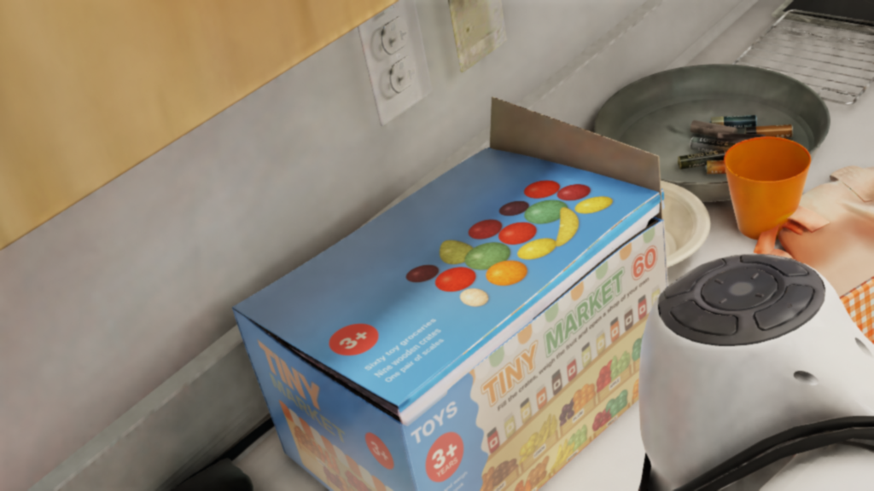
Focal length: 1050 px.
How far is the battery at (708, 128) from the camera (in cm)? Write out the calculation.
True size ≈ 4.4 cm
Endpoints: (690, 125), (728, 132)
Size in pixels = √((728 - 690)² + (132 - 125)²) = 39 px
Depth = focal length × true size / size in pixels = 1050 × 4.4 / 39 = 118.5 cm
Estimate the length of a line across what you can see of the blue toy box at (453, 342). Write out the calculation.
True size ≈ 36.7 cm
Endpoints: (301, 466), (660, 176)
Size in pixels = √((660 - 301)² + (466 - 176)²) = 461 px
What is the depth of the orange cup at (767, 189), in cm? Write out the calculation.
True size ≈ 9.3 cm
Endpoints: (767, 137), (767, 231)
Size in pixels = 231 - 137 = 94 px
Depth = focal length × true size / size in pixels = 1050 × 9.3 / 94 = 103.9 cm
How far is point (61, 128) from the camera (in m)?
0.306
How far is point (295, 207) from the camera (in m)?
0.906
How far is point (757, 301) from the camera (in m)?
0.434
